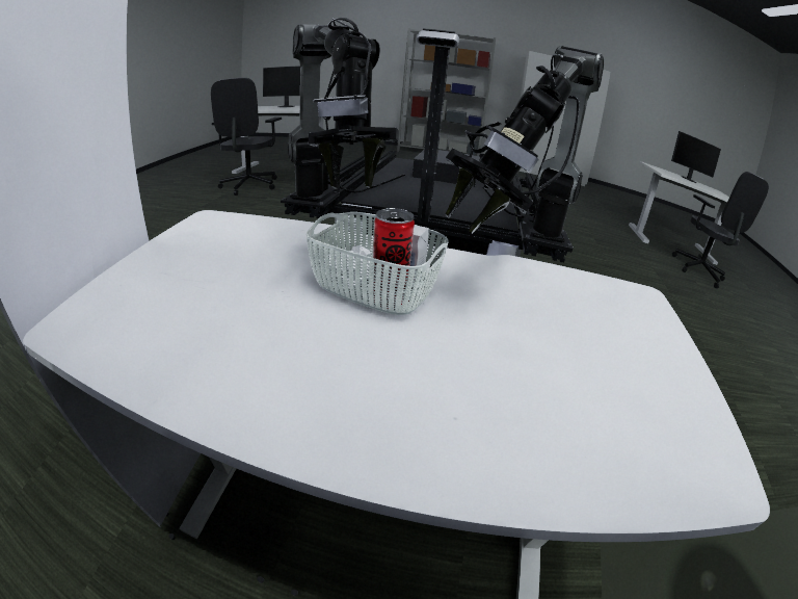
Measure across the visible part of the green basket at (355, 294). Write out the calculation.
Actual span ≈ 20.7 cm
Opposite edges: (307, 244), (436, 278)
Apparent span = √((436 − 307)² + (278 − 244)²) = 133 px
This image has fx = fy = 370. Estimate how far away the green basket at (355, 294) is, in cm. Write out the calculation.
Depth = focal length × actual span / apparent span = 370 × 20.7 / 133 = 57.6 cm
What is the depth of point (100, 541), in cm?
70.0
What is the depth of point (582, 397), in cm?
44.4
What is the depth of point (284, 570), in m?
0.793
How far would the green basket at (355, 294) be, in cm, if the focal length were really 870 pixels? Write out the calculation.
Depth = focal length × actual span / apparent span = 870 × 20.7 / 133 = 135.4 cm
